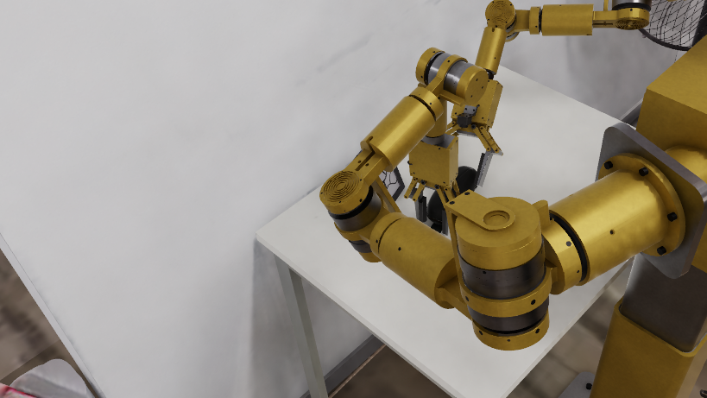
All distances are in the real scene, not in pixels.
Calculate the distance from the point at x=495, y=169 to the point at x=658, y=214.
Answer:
Best guess: 2.5 ft.
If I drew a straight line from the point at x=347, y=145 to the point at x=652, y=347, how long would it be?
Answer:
Looks like 2.5 ft.
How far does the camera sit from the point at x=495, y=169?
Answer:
Close to 5.2 ft.
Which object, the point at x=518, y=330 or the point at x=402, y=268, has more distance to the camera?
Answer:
It's the point at x=402, y=268.
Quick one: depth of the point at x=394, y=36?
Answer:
It's 5.0 ft away.
